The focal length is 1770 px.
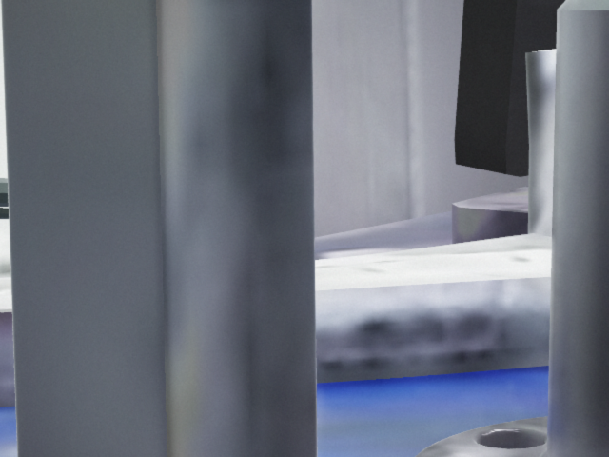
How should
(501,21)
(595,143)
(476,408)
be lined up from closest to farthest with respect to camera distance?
(595,143) < (476,408) < (501,21)

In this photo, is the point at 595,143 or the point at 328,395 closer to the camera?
the point at 595,143

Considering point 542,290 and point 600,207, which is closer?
point 600,207

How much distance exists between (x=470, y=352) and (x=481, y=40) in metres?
0.246

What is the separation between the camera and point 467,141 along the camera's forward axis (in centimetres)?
71.8

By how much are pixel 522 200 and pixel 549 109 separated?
0.448 ft

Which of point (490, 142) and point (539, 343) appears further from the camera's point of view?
point (490, 142)

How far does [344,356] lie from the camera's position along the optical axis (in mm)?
480

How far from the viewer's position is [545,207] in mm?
561

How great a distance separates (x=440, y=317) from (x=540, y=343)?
0.101 feet

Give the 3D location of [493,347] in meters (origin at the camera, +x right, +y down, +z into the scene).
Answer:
(0.052, 0.033, 0.489)

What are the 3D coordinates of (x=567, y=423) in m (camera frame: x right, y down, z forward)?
(0.050, 0.037, 0.336)

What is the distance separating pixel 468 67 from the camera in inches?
28.04

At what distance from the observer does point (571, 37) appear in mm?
328

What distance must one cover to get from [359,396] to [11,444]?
93mm

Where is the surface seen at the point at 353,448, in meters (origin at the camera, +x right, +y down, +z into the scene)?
(0.011, 0.051, 0.412)

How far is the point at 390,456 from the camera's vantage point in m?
0.405

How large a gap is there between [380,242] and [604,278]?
0.404 meters

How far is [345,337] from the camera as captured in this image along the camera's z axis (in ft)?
1.575

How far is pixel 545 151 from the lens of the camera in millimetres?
557

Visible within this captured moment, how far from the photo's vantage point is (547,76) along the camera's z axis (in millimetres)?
551

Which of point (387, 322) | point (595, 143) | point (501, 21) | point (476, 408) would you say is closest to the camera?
point (595, 143)
